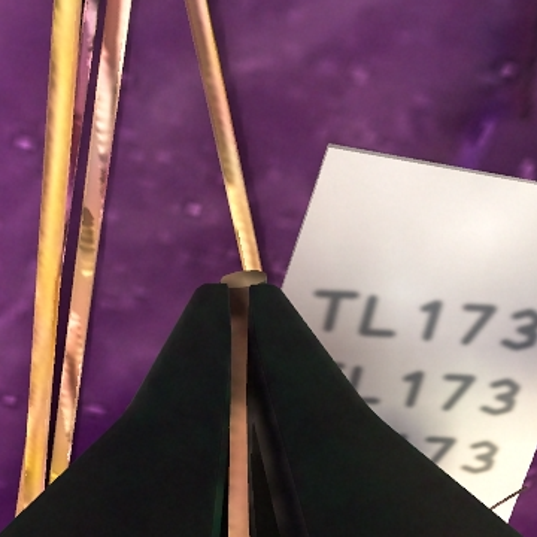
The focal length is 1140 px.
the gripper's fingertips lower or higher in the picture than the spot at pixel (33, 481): higher
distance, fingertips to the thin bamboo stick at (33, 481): 160 millimeters
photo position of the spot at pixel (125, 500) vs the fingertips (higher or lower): lower
